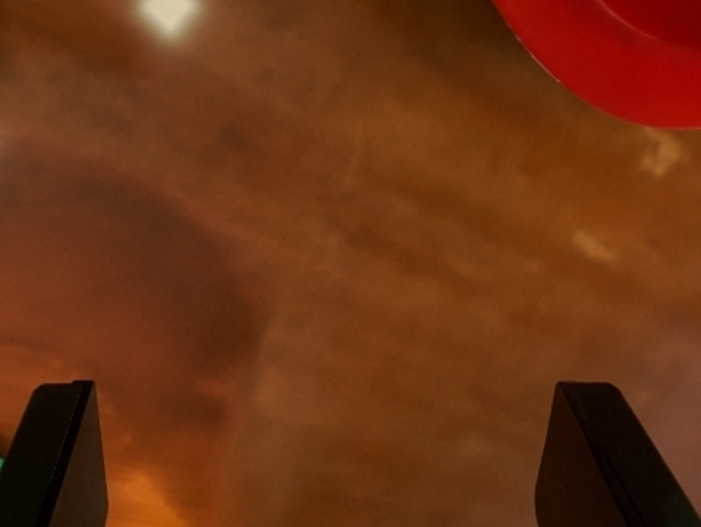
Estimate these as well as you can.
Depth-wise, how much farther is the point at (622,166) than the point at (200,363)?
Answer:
0.036 m.
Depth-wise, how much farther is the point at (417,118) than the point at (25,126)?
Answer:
0.043 m.
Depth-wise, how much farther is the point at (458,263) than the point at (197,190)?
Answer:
0.047 m.
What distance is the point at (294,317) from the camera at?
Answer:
0.230 m.
